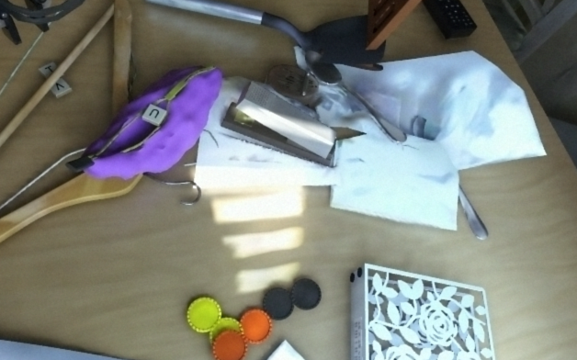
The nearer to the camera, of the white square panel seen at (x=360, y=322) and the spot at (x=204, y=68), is the white square panel seen at (x=360, y=322).
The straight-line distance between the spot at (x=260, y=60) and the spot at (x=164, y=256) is 30.5 cm.
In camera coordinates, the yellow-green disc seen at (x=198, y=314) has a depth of 40.9 cm.
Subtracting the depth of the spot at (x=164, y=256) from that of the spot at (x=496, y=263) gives 10.1 cm.
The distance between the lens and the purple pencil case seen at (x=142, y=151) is 42.5 cm.
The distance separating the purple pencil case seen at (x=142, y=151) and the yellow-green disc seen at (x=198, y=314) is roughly 17.3 cm.
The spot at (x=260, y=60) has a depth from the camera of 58.8 cm.
